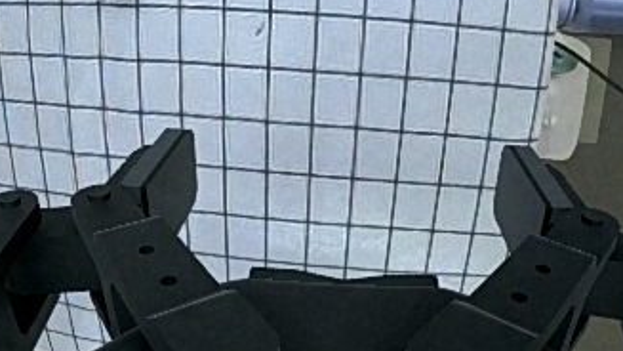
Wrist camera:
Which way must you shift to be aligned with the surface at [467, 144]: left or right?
right
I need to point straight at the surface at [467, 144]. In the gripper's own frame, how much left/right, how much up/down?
101 millimetres right and 122 millimetres down
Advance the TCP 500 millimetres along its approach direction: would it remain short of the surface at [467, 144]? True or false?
False
